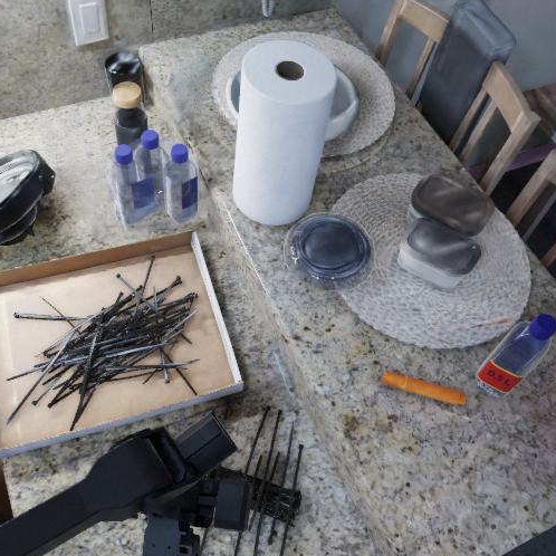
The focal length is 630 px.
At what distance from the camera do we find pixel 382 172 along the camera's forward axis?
4.031 feet

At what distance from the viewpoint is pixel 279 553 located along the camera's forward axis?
3.089 ft

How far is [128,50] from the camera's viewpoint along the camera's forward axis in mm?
1359

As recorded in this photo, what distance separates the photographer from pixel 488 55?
1282 millimetres

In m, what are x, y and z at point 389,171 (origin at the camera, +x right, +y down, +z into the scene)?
(0.218, -0.209, 1.232)

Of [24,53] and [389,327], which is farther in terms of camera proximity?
[24,53]

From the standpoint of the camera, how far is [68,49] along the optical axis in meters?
1.294

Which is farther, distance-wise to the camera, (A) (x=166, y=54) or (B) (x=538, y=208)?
(B) (x=538, y=208)

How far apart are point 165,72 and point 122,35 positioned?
0.120 m

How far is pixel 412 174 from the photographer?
1227 mm

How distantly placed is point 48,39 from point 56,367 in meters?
0.668

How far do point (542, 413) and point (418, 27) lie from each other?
90.3cm

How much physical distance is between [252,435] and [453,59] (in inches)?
36.04

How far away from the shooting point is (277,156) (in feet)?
3.220

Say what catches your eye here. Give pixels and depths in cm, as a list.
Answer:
- white paper towel roll (287, 96): 89.9 cm

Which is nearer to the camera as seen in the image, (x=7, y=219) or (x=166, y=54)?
(x=7, y=219)

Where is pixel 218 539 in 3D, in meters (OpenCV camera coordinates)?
(-0.089, 0.390, 0.943)

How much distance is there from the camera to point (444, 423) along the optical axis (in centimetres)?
95.6
